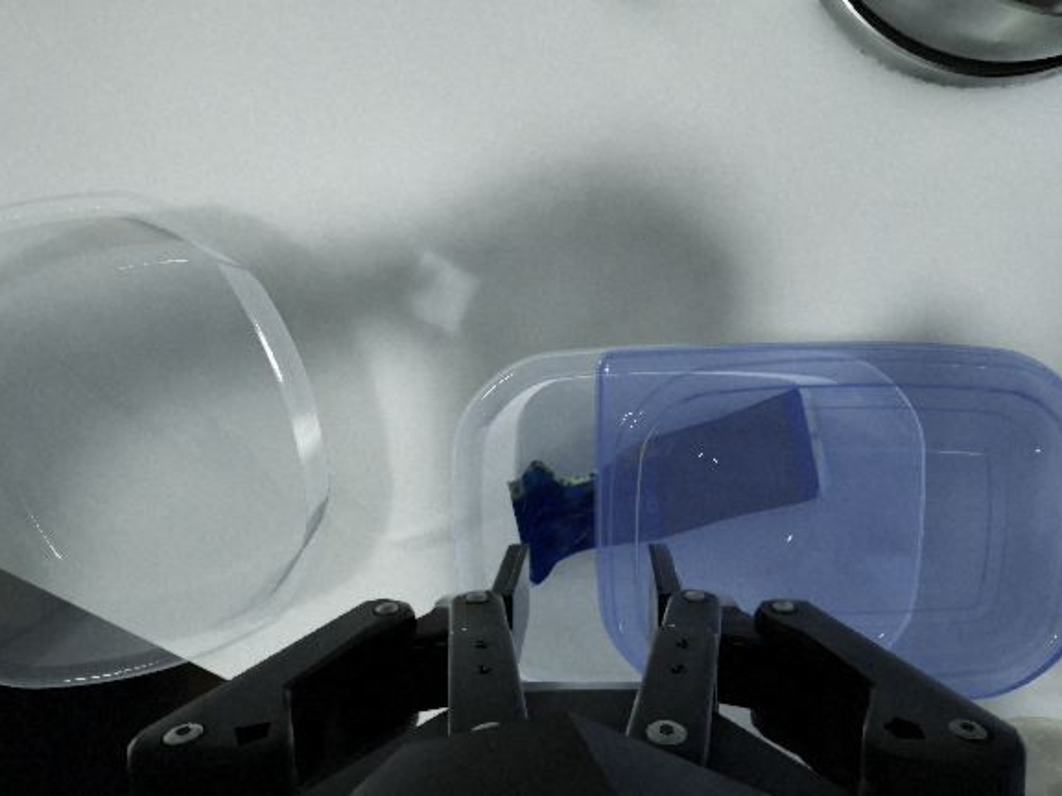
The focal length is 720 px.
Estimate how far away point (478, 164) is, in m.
0.282
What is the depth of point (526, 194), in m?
0.284
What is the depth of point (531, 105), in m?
0.279
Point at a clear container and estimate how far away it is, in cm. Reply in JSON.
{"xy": [100, 467], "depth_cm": 29.5}
